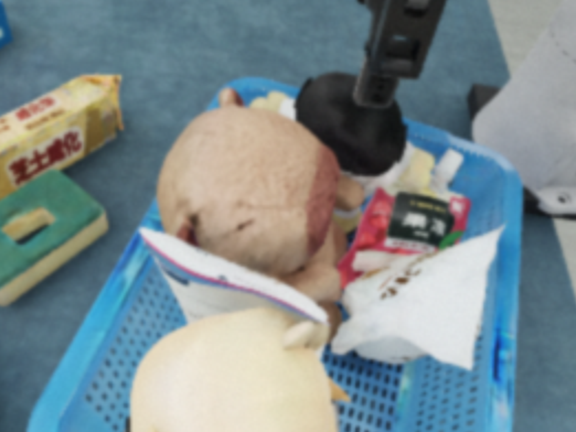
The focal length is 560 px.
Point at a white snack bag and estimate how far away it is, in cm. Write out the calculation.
Pixel: (438, 285)
Edges: (360, 276), (483, 302)
Apparent size = sqrt((483 - 360)^2 + (302 - 276)^2) = 126 px
Real size: about 9.1 cm
Distance from the camera = focal length * real size / apparent size = 560 * 9.1 / 126 = 40.4 cm
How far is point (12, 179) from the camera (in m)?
0.485
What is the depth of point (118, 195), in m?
0.522
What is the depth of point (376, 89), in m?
0.307
